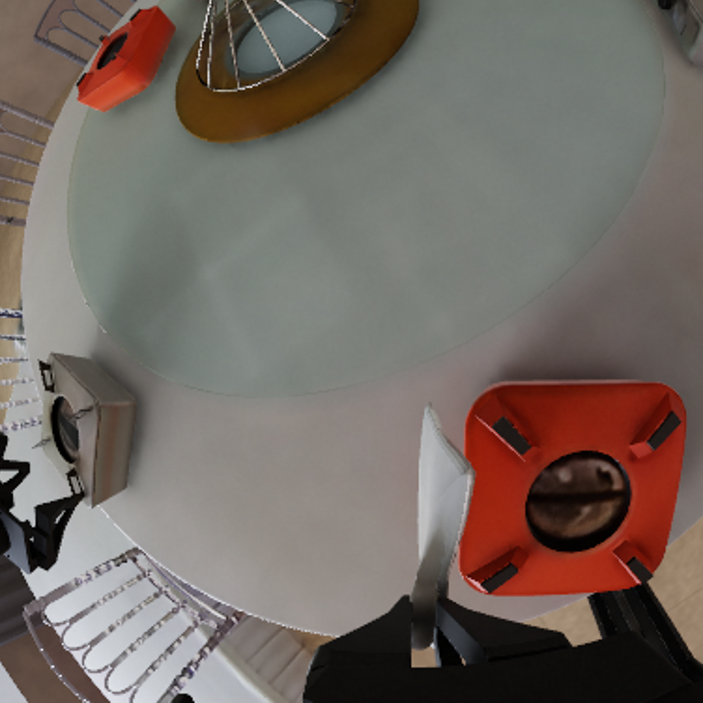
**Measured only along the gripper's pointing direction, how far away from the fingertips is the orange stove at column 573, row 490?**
roughly 12.1 cm

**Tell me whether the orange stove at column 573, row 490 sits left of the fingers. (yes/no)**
no

